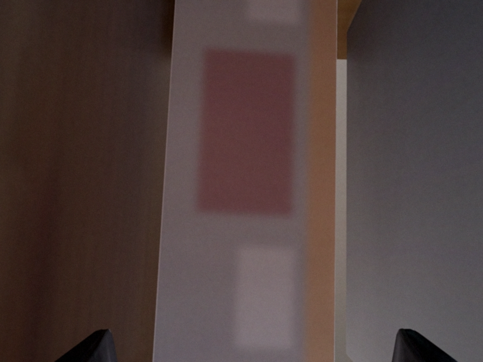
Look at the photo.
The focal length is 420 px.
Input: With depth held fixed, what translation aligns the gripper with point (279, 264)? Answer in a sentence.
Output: To face point (279, 264) head-on, the hand should translate 0.006 m to the right and 0.018 m up.
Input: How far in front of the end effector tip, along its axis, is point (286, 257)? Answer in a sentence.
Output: The along-axis distance from the fingertips to point (286, 257) works out to 0.010 m.
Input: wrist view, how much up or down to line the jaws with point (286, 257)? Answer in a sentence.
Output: According to the wrist camera, point (286, 257) sits relative to the claw's center line at 0.019 m up.
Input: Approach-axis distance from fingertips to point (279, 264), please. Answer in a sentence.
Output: Ignoring sideways offset, point (279, 264) is ahead of the fingertips along the gripper's axis by 0.009 m.
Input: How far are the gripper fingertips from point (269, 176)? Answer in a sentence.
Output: Point (269, 176) sits 0.040 m from the gripper's fingertips.
